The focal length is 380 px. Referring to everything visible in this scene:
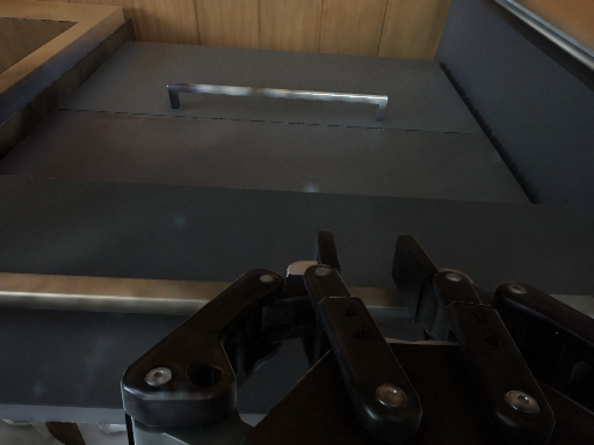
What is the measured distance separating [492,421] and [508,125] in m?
0.590

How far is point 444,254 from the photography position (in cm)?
23.2

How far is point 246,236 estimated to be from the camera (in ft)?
0.768

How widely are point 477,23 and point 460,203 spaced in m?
0.576

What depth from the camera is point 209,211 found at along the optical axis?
249mm

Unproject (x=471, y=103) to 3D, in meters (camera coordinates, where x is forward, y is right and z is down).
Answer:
(0.683, 0.314, -0.214)

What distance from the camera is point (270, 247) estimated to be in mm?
229

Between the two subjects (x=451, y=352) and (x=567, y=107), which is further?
(x=567, y=107)

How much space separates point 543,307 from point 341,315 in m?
0.064

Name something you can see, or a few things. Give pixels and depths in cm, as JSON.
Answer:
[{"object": "counter drawer", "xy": [180, 77], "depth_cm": 68.6}]

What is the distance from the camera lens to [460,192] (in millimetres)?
474

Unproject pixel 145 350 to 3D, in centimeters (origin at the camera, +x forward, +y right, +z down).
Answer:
(17.7, -7.0, 5.9)

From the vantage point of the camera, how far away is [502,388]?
0.076m

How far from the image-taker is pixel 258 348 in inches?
4.85

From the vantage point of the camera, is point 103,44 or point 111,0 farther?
point 111,0

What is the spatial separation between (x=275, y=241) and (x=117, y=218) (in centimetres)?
10.1

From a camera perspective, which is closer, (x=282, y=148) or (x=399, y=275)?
(x=399, y=275)

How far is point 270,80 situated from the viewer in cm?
69.5
